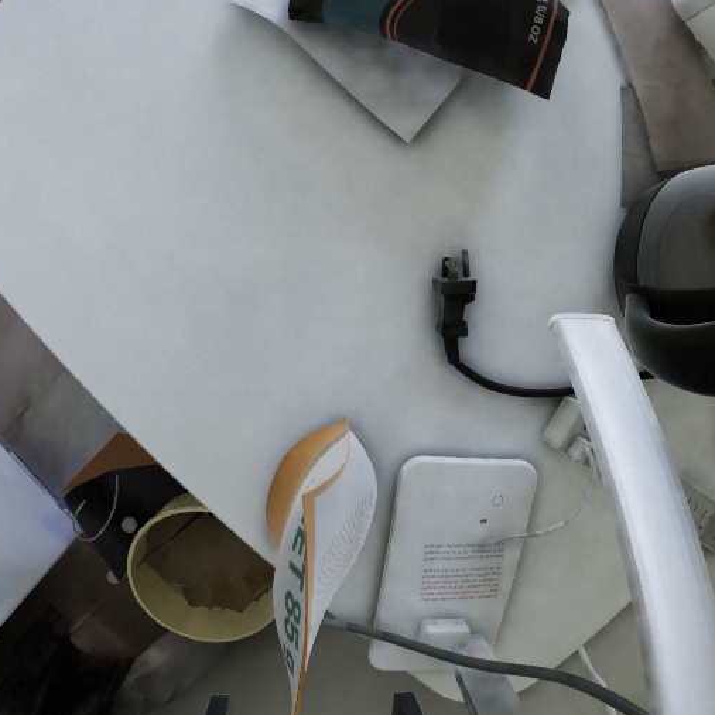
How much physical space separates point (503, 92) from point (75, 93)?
32.4cm

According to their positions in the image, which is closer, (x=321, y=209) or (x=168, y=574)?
(x=321, y=209)

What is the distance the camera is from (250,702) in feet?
2.44

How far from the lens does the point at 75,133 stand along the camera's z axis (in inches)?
12.44

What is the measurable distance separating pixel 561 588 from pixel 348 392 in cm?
26.6

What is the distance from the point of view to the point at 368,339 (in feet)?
1.17

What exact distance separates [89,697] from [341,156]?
1555 mm

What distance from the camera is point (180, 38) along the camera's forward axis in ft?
1.03

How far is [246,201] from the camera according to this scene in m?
0.34

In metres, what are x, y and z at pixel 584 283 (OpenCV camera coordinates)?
(0.175, -0.056, 0.367)

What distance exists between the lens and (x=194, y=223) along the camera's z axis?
1.100ft

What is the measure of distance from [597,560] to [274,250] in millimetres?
377

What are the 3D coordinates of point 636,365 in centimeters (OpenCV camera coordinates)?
(22.9, 0.7, 38.1)

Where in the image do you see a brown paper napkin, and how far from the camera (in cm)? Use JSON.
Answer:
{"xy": [673, 48], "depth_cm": 34.6}

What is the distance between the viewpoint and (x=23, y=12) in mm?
293

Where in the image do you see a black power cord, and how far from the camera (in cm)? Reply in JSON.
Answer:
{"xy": [447, 322], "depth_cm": 34.2}

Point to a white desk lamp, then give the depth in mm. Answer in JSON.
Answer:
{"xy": [676, 704], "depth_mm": 110}

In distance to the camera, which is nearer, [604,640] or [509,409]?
[509,409]

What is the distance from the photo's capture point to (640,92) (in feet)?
1.14

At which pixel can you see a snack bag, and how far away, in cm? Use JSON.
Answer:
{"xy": [515, 33], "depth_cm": 26.9}

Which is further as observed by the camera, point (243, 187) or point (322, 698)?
point (322, 698)
